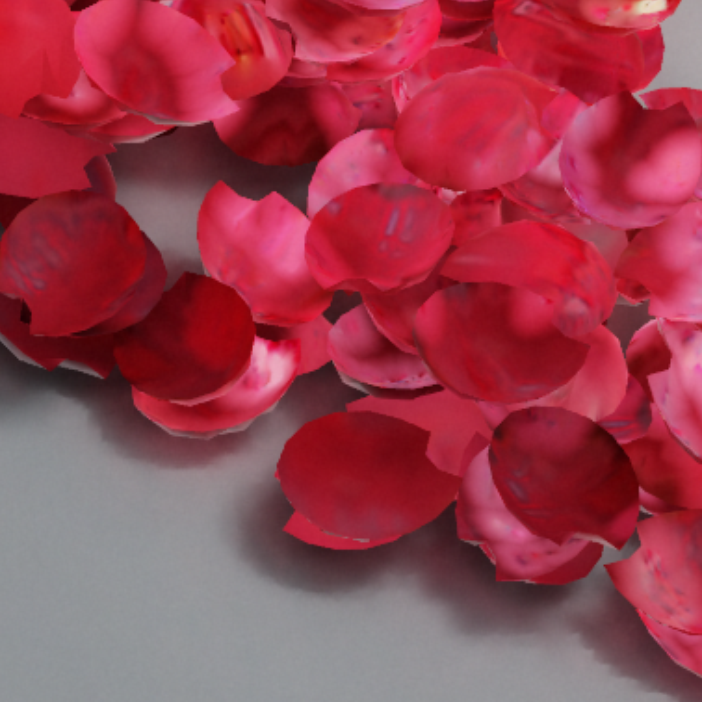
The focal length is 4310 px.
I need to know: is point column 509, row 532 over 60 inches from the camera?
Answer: no
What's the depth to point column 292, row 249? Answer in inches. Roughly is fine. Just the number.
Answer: 47
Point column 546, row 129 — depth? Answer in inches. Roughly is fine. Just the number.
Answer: 48
